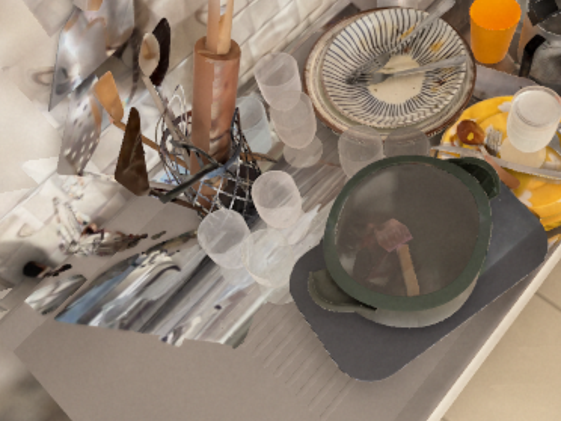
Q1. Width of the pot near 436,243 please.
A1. 19.7 cm

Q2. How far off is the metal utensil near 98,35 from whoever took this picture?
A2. 73.4 cm

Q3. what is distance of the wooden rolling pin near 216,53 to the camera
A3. 71.9 cm

